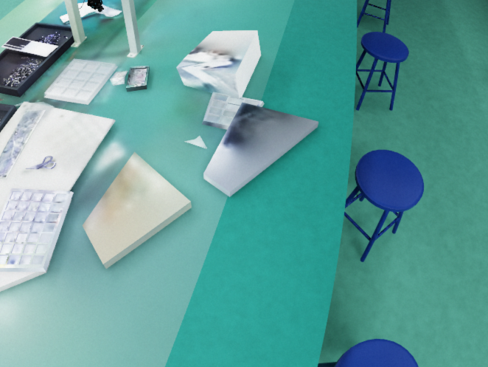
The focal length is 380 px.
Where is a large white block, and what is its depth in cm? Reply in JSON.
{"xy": [235, 51], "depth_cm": 132.2}
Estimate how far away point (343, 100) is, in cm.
131.8
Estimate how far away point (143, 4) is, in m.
1.822
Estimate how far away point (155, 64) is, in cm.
146.9
